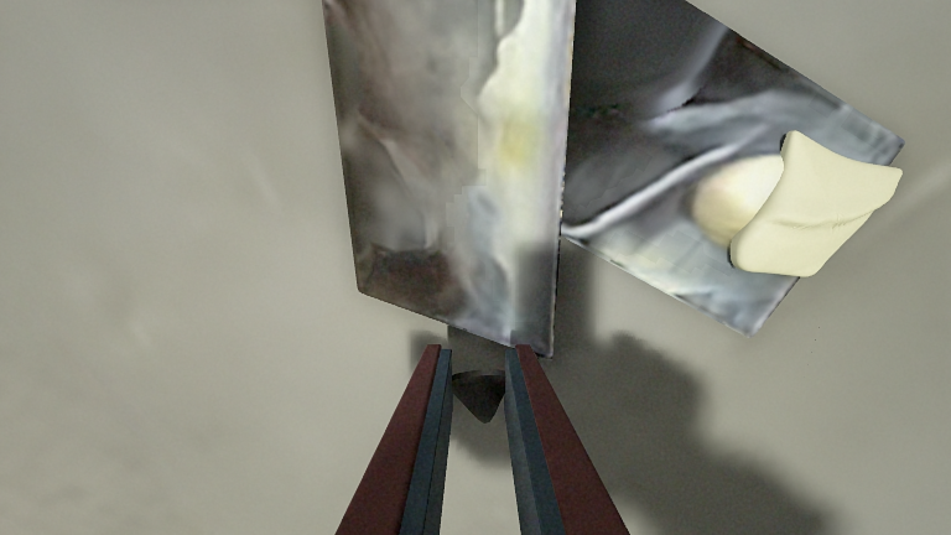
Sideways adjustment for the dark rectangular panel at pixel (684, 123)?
right 62 mm

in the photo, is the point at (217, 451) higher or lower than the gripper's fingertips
lower

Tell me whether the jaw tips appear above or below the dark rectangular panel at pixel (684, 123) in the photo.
below

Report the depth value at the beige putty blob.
87 mm

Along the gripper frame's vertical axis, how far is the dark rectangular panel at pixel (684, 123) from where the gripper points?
up 73 mm

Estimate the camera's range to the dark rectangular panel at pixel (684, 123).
91 mm

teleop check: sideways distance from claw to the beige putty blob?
right 102 mm

